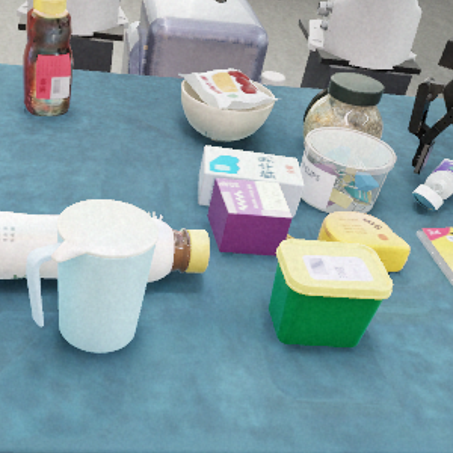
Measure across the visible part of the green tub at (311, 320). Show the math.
True span ≈ 8.3 cm
Edge pixels: (270, 298), (363, 332)
Span in pixels = √((363 - 270)² + (332 - 298)²) = 99 px
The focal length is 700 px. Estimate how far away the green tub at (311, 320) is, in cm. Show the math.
Distance = focal length · true span / span in pixels = 700 · 8.3 / 99 = 58.7 cm
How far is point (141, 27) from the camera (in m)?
1.27
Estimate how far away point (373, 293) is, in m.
0.55
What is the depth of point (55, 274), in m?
0.60
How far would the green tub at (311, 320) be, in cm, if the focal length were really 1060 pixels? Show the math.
Distance = focal length · true span / span in pixels = 1060 · 8.3 / 99 = 88.9 cm
